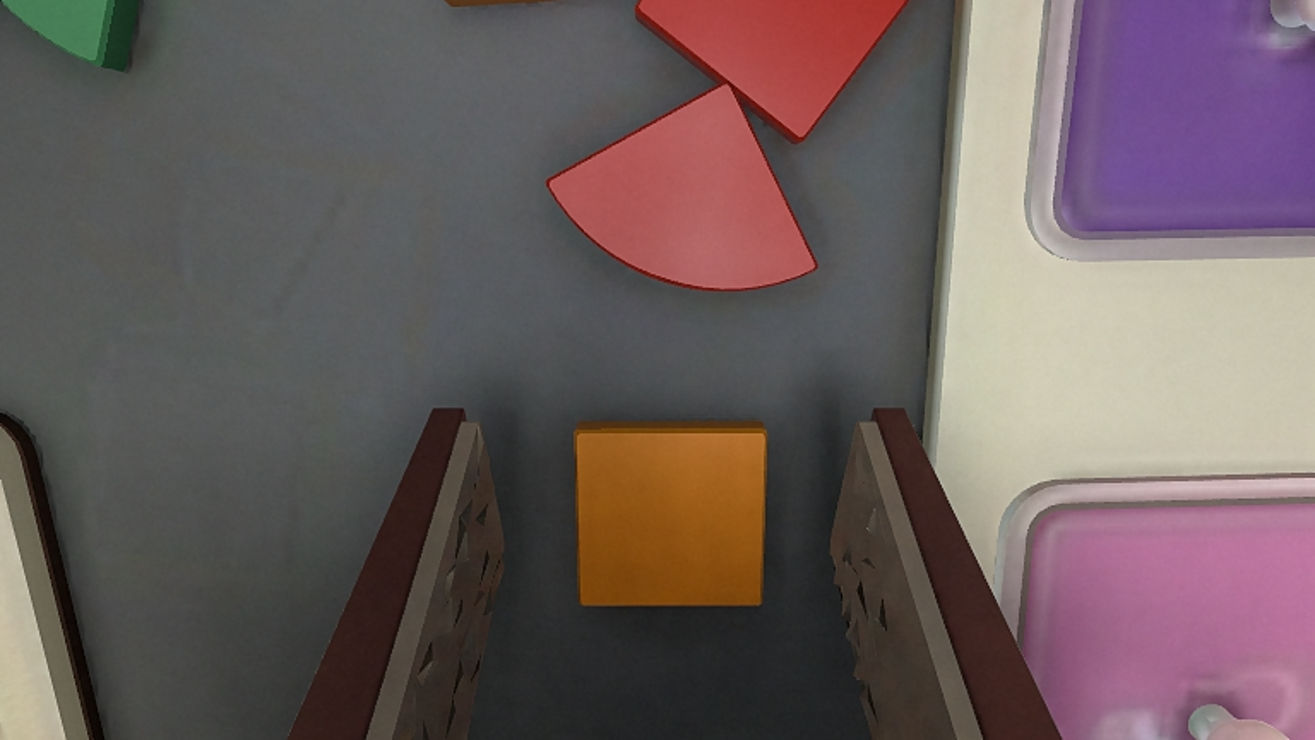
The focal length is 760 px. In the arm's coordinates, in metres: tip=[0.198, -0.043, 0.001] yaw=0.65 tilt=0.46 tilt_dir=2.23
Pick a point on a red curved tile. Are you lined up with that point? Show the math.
Red curved tile: at (723, 189)
Going straight down, the gripper lands at: (666, 457)
Offset right in the image: about 0.007 m
Offset up in the image: about 0.036 m
Image right, in the arm's axes = (cos(yaw), sin(yaw)) = (cos(0.65), sin(0.65)) = (0.796, 0.605)
Image up, in the arm's axes = (-sin(yaw), cos(yaw)) = (-0.605, 0.796)
Move = offset right * image right + offset up * image up = 0.007 * (0.796, 0.605) + 0.036 * (-0.605, 0.796) = (-0.016, 0.033) m
Target = tip + move = (0.198, -0.043) + (-0.016, 0.033) = (0.182, -0.010) m
Length of the move = sqrt((-0.016)^2 + 0.033^2) = 0.037 m
Lined up (within 0.02 m)? 0.037 >= 0.02, so no
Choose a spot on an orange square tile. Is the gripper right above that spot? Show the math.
Orange square tile: at (706, 483)
Going straight down, the gripper lands at: (666, 457)
Offset right in the image: about 0.006 m
Offset up in the image: about -0.003 m
Image right, in the arm's axes = (cos(yaw), sin(yaw)) = (cos(0.65), sin(0.65)) = (0.796, 0.605)
Image up, in the arm's axes = (-sin(yaw), cos(yaw)) = (-0.605, 0.796)
Move = offset right * image right + offset up * image up = 0.006 * (0.796, 0.605) + (-0.003) * (-0.605, 0.796) = (0.007, 0.001) m
Target = tip + move = (0.198, -0.043) + (0.007, 0.001) = (0.205, -0.042) m
Length of the move = sqrt(0.007^2 + 0.001^2) = 0.007 m
Lined up (within 0.02 m)? 0.007 < 0.02, so yes
